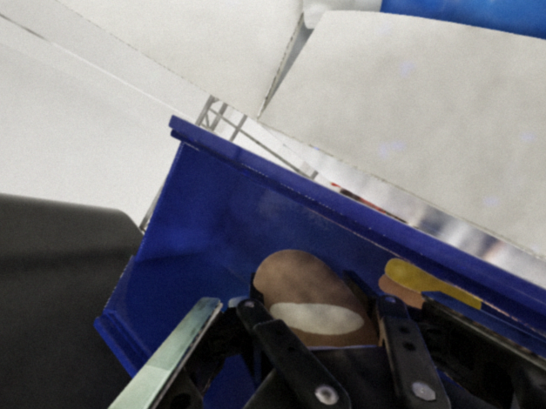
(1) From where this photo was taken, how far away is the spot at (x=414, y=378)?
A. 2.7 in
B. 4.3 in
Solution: A
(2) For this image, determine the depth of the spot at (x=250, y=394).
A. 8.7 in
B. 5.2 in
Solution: B
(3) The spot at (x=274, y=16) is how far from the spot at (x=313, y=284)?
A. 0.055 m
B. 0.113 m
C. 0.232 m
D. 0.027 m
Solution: B
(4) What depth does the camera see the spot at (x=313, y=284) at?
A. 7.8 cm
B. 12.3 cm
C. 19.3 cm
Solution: B
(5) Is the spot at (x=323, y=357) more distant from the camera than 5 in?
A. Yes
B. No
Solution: B
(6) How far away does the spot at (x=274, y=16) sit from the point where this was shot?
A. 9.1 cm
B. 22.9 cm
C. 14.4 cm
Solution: A
